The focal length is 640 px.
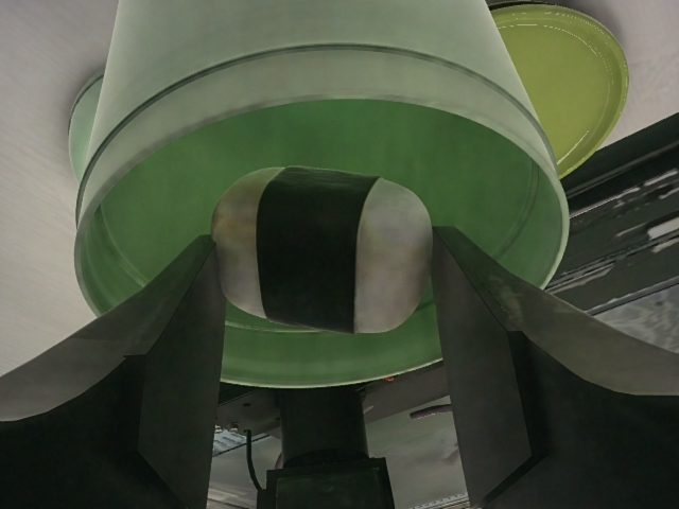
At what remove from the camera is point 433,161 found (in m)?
0.204

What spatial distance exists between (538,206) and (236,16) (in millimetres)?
79

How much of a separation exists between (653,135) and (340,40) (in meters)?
0.308

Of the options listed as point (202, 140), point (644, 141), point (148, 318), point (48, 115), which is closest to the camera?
point (148, 318)

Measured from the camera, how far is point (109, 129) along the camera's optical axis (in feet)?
0.375

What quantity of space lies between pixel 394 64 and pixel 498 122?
0.065 ft

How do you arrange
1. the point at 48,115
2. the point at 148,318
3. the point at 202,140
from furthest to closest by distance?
1. the point at 48,115
2. the point at 202,140
3. the point at 148,318

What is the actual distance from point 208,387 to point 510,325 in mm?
65

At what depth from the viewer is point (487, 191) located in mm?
175

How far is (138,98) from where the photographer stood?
111 mm

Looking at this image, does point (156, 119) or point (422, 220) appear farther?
point (422, 220)

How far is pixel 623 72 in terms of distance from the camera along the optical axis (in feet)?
0.920

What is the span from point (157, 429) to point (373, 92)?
0.059 m

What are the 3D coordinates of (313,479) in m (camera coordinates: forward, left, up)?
(0.408, 0.017, -0.144)

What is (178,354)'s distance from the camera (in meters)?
0.101

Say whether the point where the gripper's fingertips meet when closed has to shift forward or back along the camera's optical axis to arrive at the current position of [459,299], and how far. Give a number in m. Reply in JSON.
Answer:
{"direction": "back", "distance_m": 0.022}

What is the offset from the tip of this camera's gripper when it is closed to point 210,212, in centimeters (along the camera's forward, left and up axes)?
(6.1, 3.6, 0.7)

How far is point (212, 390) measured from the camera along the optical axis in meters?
0.131

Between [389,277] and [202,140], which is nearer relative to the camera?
[389,277]

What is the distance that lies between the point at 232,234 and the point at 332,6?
0.161 feet

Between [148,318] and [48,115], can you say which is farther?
[48,115]

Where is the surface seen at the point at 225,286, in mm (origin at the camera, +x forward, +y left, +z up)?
(139, 25, -7)

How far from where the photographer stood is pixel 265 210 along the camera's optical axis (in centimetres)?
12.9

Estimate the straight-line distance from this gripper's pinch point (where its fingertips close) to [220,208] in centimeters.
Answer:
2.2

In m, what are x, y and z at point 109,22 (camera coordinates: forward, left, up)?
(0.255, 0.092, 0.093)

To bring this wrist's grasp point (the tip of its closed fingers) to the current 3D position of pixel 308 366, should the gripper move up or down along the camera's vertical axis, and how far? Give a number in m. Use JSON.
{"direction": "down", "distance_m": 0.038}

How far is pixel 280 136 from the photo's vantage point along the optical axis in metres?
0.237
